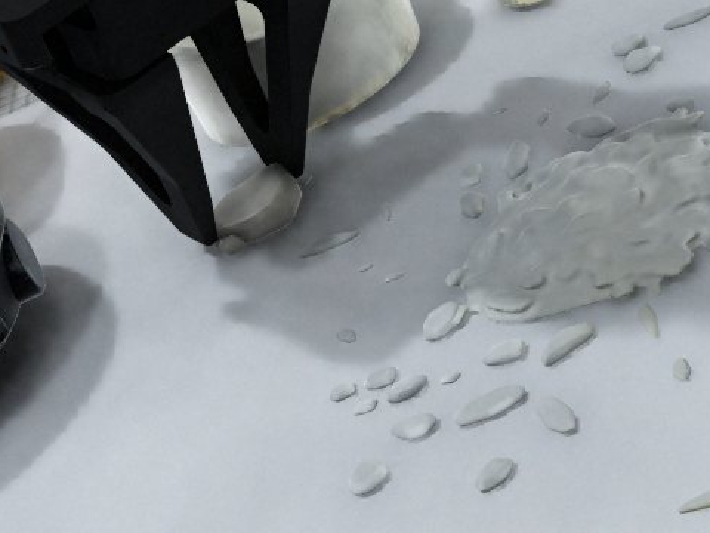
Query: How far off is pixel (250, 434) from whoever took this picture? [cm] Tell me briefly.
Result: It's about 41.6 cm away.
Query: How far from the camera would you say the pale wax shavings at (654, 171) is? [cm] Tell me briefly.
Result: 42.5 cm.
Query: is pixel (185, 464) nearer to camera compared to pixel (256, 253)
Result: Yes.
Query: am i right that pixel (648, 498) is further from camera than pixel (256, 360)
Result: No.
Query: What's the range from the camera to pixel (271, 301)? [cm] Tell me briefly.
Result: It's 46.4 cm away.
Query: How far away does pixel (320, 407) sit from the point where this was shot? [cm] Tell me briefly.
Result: About 41.2 cm from the camera.
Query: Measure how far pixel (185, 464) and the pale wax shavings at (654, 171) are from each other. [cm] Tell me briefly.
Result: Approximately 12.8 cm.
